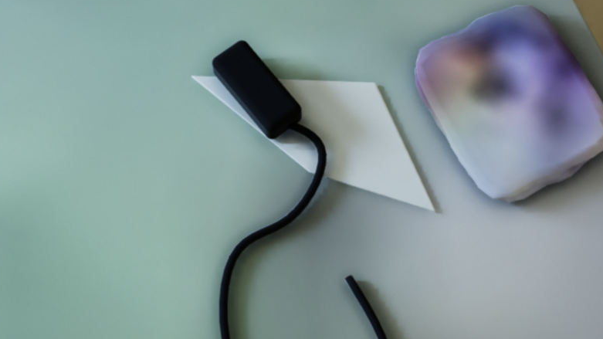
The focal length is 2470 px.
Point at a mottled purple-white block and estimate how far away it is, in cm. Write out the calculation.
Pixel: (487, 88)
Edge pixels: (467, 27), (561, 180)
Size in pixels = √((561 - 467)² + (180 - 27)²) = 180 px
Real size ≈ 13.1 cm
Depth = focal length × real size / size in pixels = 2470 × 13.1 / 180 = 179.8 cm
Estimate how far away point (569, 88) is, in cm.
173.8
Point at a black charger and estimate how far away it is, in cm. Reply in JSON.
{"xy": [254, 97], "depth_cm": 171.7}
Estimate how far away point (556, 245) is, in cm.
171.3
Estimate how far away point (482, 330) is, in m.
1.689
